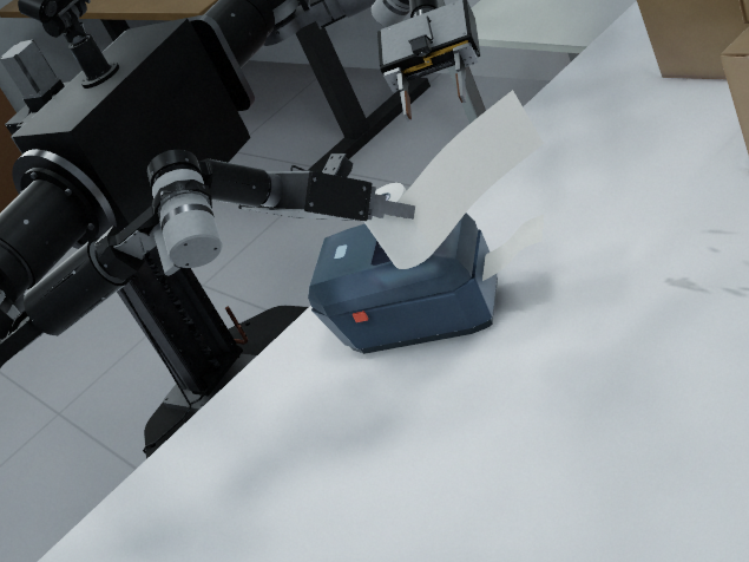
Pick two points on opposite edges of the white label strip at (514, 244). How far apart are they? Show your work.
Real span ≈ 10.3 cm
Opposite edges: (483, 267), (543, 224)
Apparent span = sqrt((543 - 483)^2 + (267 - 224)^2) = 74 px
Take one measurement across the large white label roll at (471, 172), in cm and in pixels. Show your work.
Real span ≈ 24.4 cm
Opposite edges: (378, 241), (534, 127)
Apparent span = sqrt((534 - 378)^2 + (241 - 127)^2) = 193 px
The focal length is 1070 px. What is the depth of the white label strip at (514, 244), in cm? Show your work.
Depth = focal length * real span / apparent span = 1070 * 10.3 / 74 = 148.9 cm
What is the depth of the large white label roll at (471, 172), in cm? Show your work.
Depth = focal length * real span / apparent span = 1070 * 24.4 / 193 = 135.3 cm
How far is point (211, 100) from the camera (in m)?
1.888
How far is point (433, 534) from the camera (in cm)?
121.5
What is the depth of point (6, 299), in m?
1.649
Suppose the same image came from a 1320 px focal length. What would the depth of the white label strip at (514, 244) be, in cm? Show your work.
Depth = focal length * real span / apparent span = 1320 * 10.3 / 74 = 183.7 cm
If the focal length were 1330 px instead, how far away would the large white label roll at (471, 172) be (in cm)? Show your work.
Depth = focal length * real span / apparent span = 1330 * 24.4 / 193 = 168.1 cm
